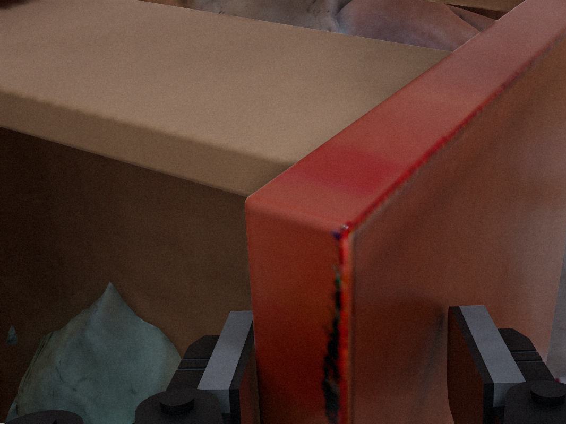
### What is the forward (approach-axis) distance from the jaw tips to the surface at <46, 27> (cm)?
~8.4 cm

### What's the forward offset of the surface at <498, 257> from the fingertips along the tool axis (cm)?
~3.5 cm

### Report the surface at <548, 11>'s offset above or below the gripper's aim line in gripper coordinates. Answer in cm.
6.8 cm up

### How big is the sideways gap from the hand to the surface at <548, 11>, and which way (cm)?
5.0 cm right

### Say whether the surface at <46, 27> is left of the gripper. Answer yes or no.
yes

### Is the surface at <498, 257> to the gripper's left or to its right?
right

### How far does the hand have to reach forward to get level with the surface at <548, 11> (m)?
~0.068 m

